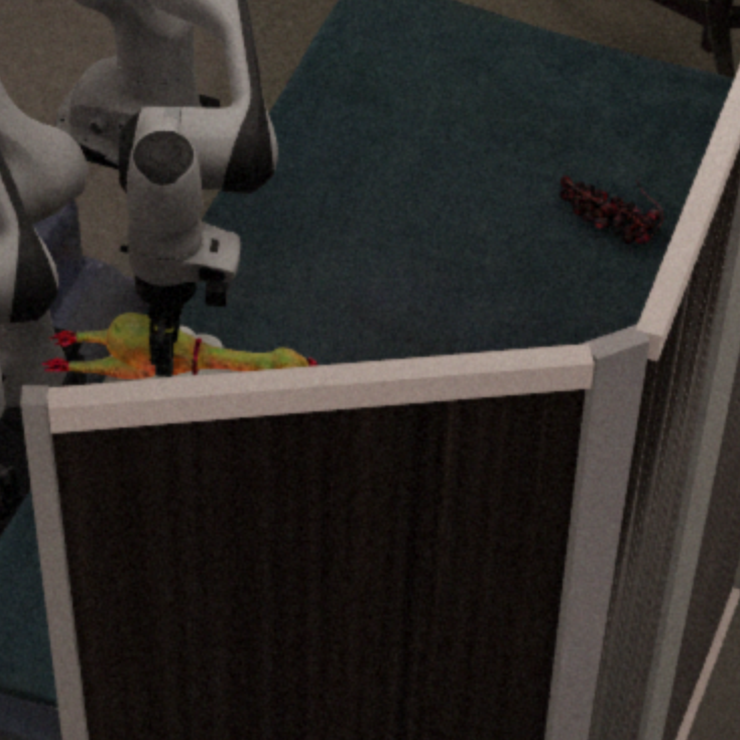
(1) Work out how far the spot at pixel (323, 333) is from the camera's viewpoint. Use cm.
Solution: about 345 centimeters
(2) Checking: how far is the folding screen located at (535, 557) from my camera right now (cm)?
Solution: about 228 centimeters
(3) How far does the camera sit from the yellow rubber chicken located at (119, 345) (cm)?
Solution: about 306 centimeters
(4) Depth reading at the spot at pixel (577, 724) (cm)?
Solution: about 250 centimeters
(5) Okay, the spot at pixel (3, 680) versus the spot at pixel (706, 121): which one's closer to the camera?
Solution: the spot at pixel (3, 680)
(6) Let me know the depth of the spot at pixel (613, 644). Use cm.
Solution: about 259 centimeters
